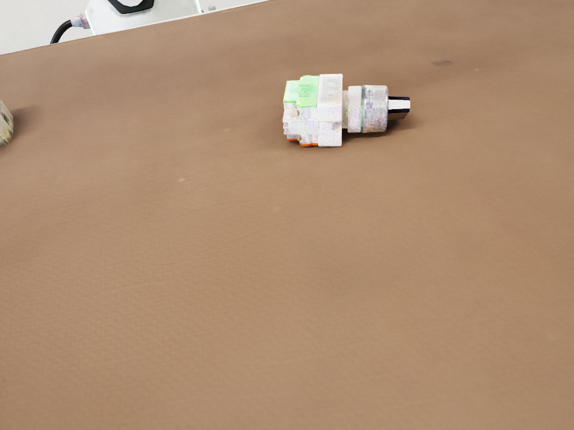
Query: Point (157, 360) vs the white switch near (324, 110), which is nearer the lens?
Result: point (157, 360)
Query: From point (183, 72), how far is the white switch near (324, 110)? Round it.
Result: about 7 inches
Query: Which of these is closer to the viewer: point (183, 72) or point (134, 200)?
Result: point (134, 200)
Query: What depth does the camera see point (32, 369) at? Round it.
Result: about 7 inches
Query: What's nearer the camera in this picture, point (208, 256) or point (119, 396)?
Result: point (119, 396)
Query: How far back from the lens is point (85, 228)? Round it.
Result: about 9 inches
